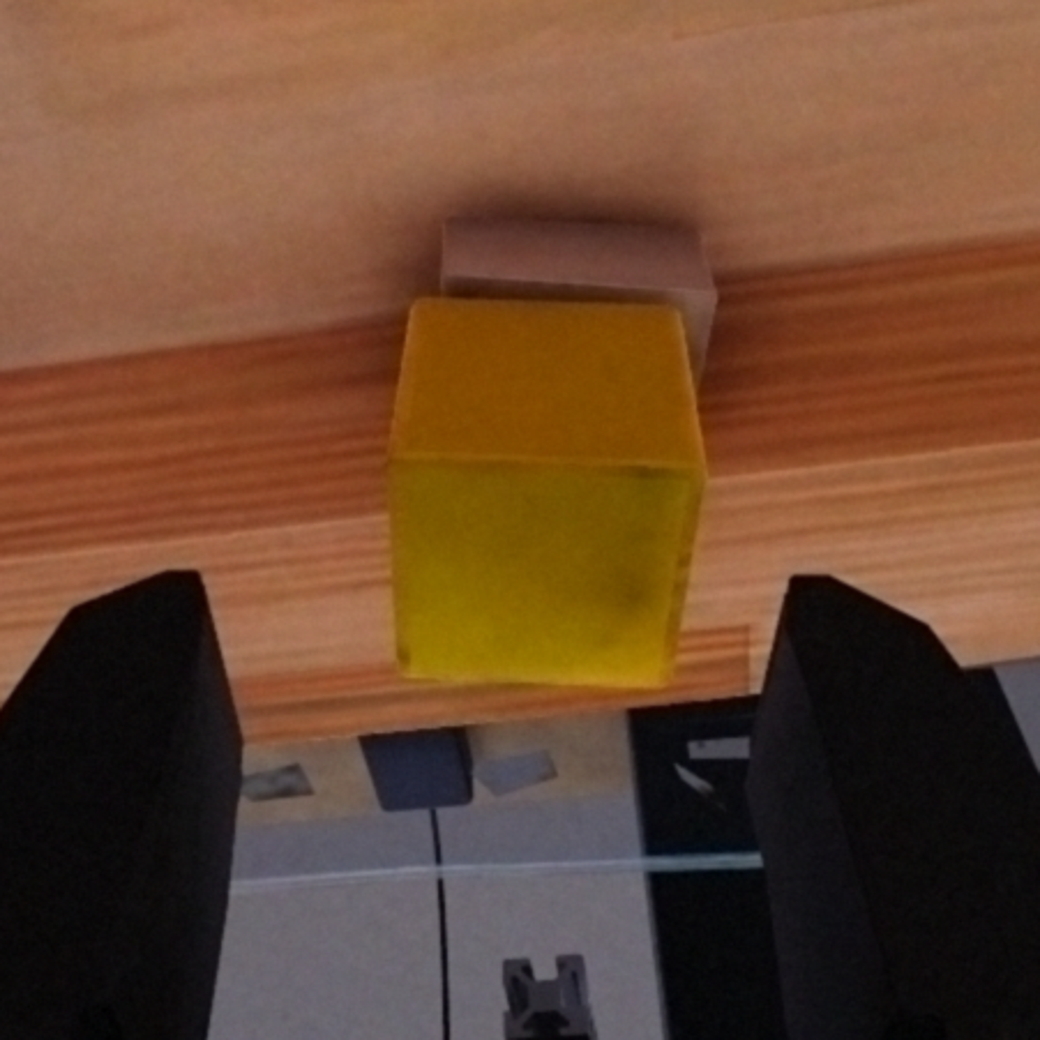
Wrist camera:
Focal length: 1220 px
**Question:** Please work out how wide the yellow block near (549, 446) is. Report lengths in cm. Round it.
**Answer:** approximately 3 centimetres

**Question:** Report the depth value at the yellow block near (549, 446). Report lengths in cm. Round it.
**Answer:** approximately 11 centimetres

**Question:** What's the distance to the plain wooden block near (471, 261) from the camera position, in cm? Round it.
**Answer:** approximately 13 centimetres

